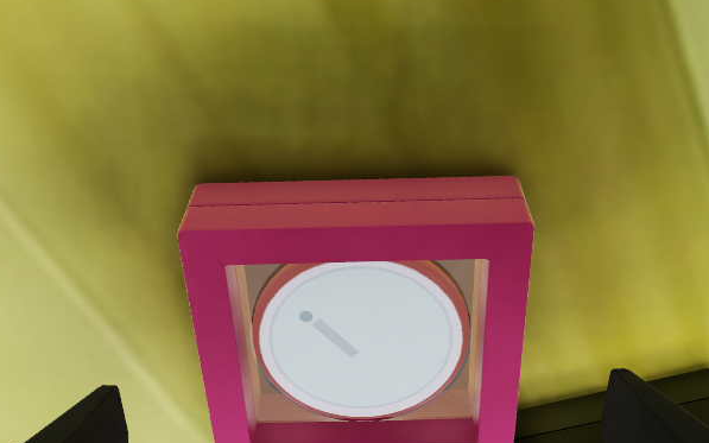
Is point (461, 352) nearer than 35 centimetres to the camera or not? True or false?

True

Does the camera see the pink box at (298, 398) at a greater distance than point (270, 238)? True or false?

True

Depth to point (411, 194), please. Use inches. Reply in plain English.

Seen from the camera, point (411, 194) lies at a depth of 6.3 inches.

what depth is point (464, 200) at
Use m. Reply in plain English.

Along the camera's viewing axis, point (464, 200) is 0.156 metres out.

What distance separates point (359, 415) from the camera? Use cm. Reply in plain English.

The range from the camera to point (359, 415) is 18.3 centimetres.

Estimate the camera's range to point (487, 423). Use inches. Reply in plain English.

The z-distance from the camera to point (487, 423) is 6.9 inches.

